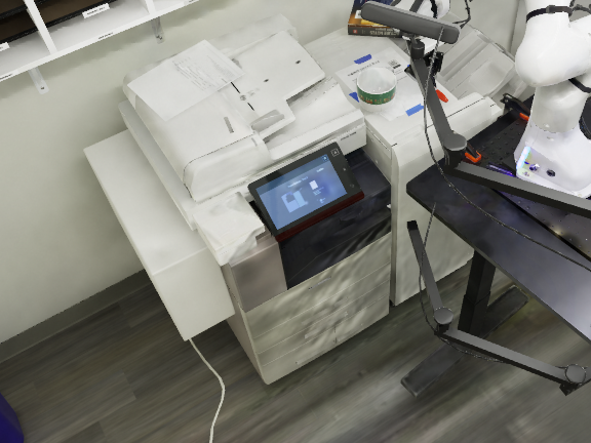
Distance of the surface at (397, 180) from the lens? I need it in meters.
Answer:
2.05
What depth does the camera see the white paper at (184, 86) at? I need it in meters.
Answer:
1.98
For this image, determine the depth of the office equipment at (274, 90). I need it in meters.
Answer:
1.97
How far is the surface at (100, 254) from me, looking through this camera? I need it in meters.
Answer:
2.72
